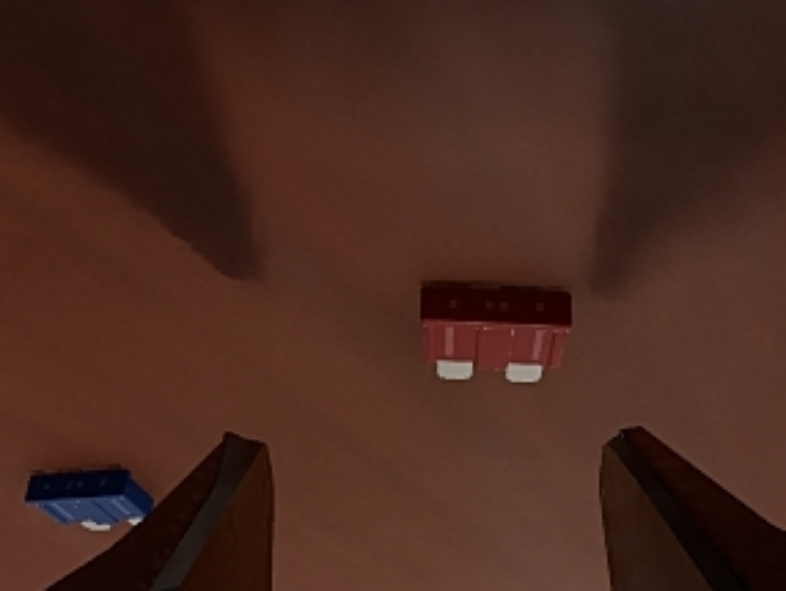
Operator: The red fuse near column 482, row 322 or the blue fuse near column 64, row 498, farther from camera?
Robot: The blue fuse
